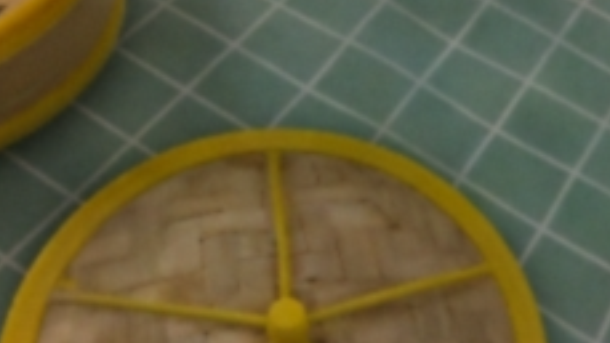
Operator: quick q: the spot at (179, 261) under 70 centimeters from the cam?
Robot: yes
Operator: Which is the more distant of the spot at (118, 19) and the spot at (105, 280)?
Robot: That would be the spot at (118, 19).
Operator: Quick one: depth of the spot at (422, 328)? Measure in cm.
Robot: 31.3 centimeters or so.
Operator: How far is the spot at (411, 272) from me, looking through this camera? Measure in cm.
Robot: I'd estimate 32.7 centimeters.
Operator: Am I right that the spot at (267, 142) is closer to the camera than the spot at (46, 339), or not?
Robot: no
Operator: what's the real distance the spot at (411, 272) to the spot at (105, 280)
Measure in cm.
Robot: Approximately 12.5 centimeters.
